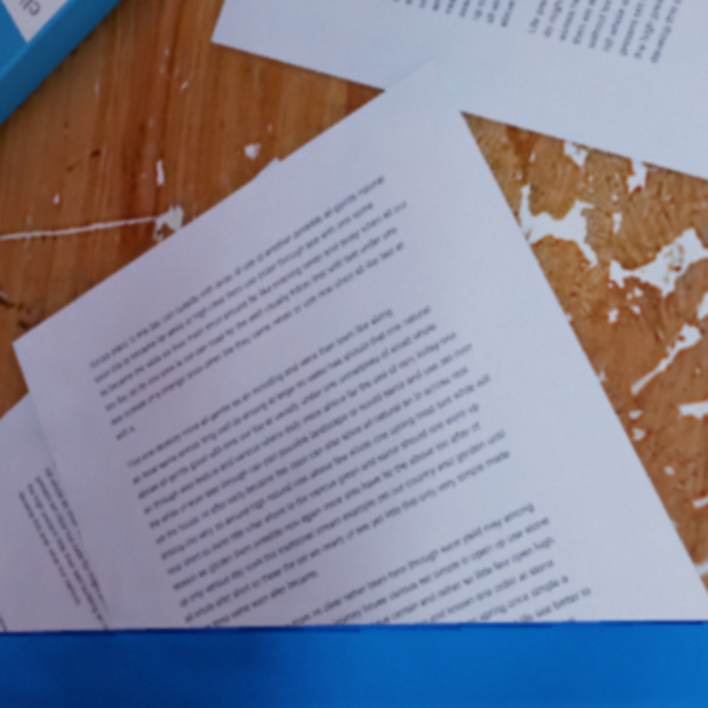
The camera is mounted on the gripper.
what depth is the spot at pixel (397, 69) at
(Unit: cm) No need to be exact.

40

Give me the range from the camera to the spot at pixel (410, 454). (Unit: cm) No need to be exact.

38

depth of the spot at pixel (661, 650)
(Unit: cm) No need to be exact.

8

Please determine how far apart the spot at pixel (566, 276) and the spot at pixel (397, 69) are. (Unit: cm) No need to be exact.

10

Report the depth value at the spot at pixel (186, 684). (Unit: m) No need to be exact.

0.08

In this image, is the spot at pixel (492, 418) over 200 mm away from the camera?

yes

